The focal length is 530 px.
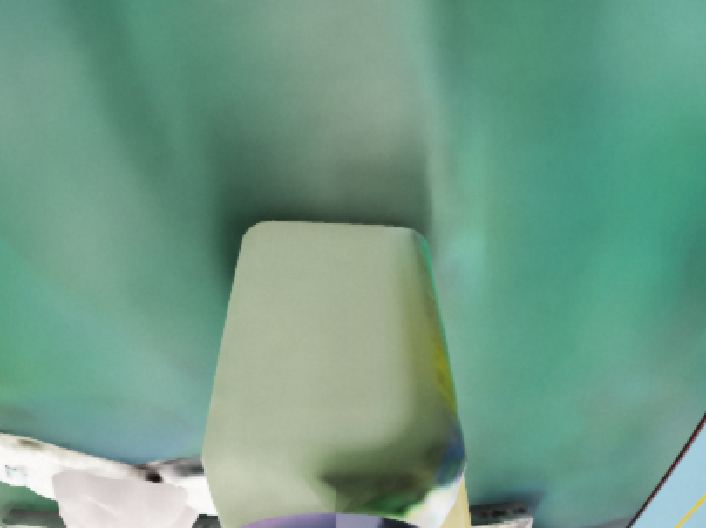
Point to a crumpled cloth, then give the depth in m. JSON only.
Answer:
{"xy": [133, 514], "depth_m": 0.231}

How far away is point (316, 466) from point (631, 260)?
0.429 ft

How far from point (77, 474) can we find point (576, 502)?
0.987ft

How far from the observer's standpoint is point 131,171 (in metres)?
0.137

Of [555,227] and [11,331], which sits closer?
[555,227]

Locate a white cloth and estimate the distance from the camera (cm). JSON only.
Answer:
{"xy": [189, 476], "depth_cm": 23.8}

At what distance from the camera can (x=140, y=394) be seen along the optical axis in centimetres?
20.5

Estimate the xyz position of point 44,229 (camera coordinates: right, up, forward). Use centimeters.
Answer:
(-9.8, 1.3, 14.8)

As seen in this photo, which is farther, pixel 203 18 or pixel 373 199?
pixel 373 199

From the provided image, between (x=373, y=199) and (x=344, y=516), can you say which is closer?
(x=344, y=516)

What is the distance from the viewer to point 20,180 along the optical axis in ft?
0.444

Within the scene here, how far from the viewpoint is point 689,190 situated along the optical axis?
0.144 meters

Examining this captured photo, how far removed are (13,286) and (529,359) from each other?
0.197 m

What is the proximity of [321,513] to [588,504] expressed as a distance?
0.951 feet

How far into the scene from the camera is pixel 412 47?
4.66 inches

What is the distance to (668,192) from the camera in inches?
5.69

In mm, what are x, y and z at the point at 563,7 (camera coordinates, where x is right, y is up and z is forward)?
(51, 63, 110)

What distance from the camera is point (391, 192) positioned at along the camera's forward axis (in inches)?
5.72

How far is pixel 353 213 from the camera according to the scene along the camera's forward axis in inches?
5.89
